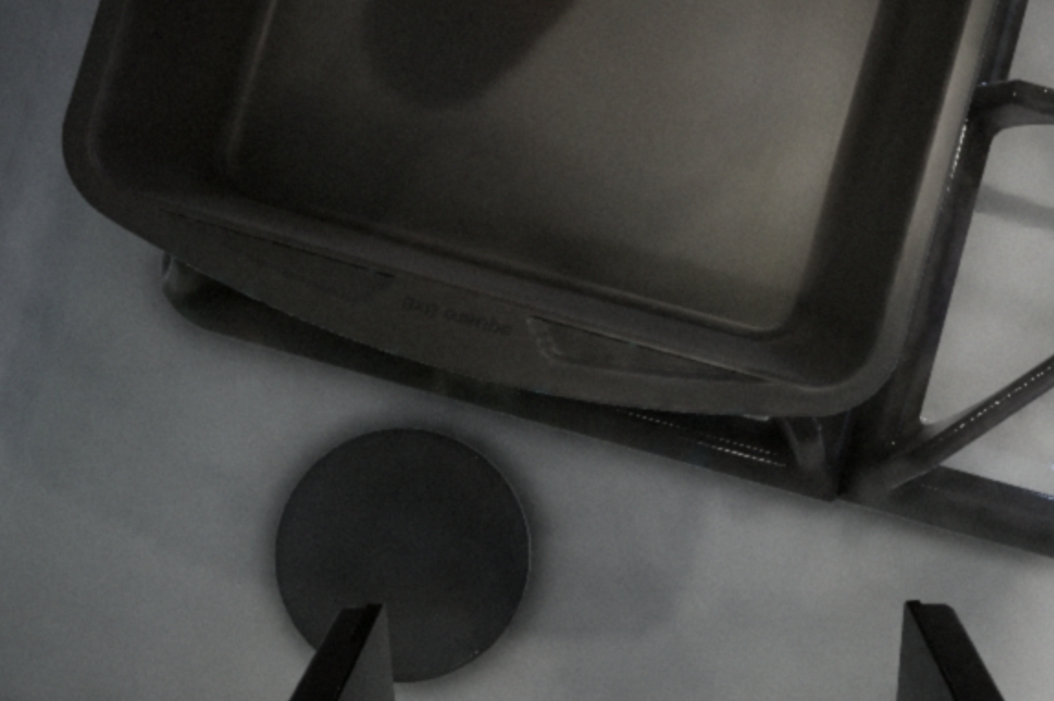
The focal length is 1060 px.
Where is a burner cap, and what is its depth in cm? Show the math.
Location: (338, 523)
Edge pixels: (286, 502), (521, 600)
Size in the image = √((521 - 286)² + (600 - 502)²) = 255 px
Actual size ≈ 8.0 cm
Depth = focal length · actual size / size in the image = 1060 · 8.0 / 255 = 33.3 cm
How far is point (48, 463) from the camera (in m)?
0.339
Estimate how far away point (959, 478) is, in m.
0.336
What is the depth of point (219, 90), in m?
0.303
